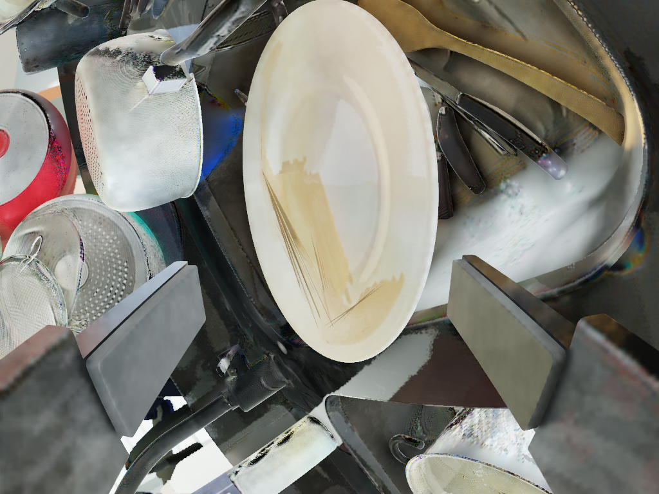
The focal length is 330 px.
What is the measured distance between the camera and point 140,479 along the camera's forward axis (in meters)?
0.256

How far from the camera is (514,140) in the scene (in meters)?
0.208

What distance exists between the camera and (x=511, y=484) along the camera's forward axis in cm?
20.4

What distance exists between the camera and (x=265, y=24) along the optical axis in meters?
0.239

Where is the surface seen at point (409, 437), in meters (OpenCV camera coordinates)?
(0.087, 0.208, 0.313)

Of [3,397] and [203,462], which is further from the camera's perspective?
[203,462]

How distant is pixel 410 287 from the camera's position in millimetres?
152

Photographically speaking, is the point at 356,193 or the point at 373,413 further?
the point at 373,413

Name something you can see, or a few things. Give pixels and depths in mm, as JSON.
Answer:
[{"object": "black-handled knife", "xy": [538, 152], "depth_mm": 199}, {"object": "cream plate", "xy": [317, 188], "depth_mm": 247}, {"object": "dark-handled utensil", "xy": [463, 158], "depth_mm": 252}, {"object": "wooden spoon", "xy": [401, 13], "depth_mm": 227}, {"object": "plastic bottle", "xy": [264, 466], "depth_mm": 309}]

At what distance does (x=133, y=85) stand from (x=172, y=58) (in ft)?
0.138

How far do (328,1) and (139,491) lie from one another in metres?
0.550

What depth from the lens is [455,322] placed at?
3.30 inches

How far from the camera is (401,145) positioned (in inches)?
5.79

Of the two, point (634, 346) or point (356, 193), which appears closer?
point (634, 346)

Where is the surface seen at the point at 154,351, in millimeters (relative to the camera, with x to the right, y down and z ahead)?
(-36, 22, 59)

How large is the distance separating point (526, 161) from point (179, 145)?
0.950 ft

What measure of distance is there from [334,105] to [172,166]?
0.159 meters

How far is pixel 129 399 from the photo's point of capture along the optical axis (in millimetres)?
47
